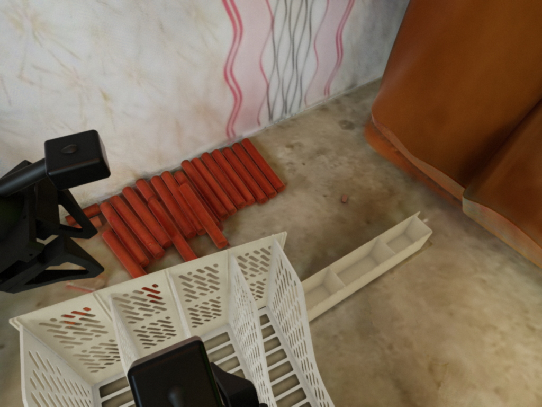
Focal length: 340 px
deeper of the white plastic rack located at (x=240, y=351) and the cream perforated rack located at (x=101, y=308) ... The white plastic rack.
nearest pick (the cream narrow compartment tray located at (x=378, y=254), the red cylindrical rod located at (x=244, y=174)) ... The cream narrow compartment tray.
camera depth of the spot at pixel (x=399, y=110) ... 88.5 cm.
the spot at pixel (x=53, y=249) depth value ... 29.0 cm.
